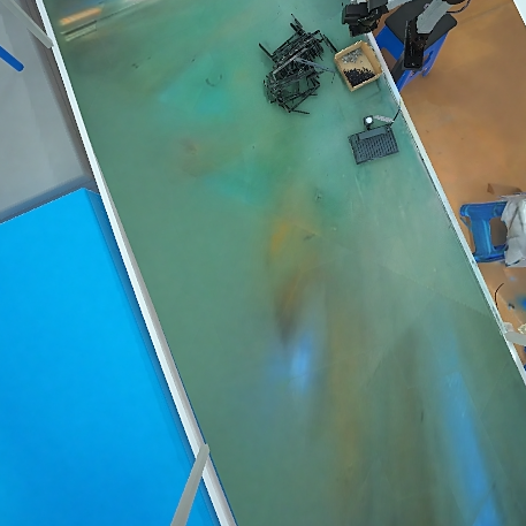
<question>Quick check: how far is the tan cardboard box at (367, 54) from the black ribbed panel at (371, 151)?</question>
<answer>approx. 1.4 feet</answer>
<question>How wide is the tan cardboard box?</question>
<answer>approx. 0.5 feet</answer>
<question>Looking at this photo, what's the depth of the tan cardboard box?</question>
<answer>approx. 5.9 feet</answer>
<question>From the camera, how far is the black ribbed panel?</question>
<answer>approx. 5.8 feet</answer>
